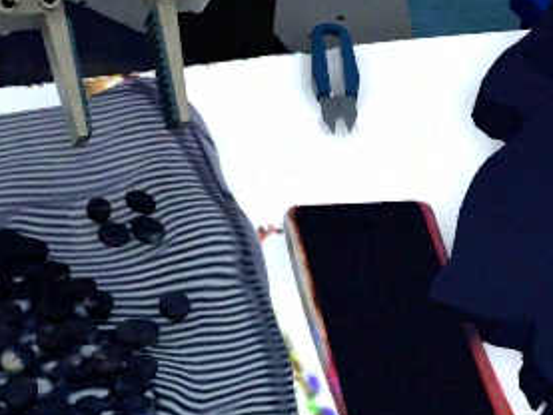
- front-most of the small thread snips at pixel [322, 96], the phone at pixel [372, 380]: The phone.
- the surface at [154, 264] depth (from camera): 65.0 cm.
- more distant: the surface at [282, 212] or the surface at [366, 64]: The surface at [366, 64].
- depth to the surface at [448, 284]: 65.1 cm.
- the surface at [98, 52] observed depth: 88.3 cm.
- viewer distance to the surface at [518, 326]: 63.3 cm.
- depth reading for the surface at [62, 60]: 62.1 cm.
